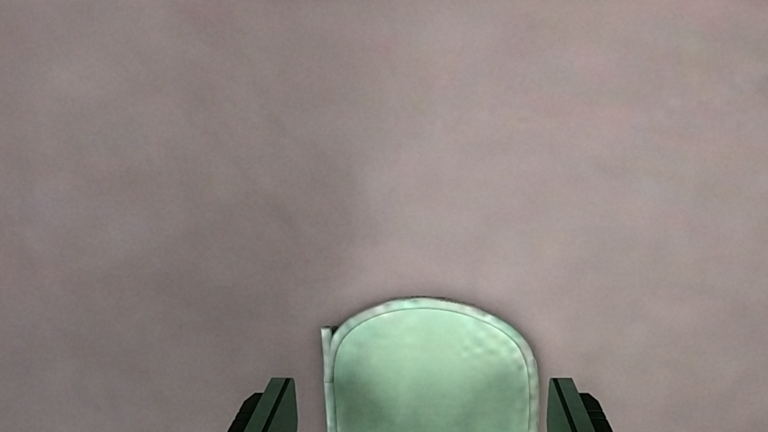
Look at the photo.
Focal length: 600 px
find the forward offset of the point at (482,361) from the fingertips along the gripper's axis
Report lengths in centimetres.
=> 2.2
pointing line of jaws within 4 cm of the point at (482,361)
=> Yes
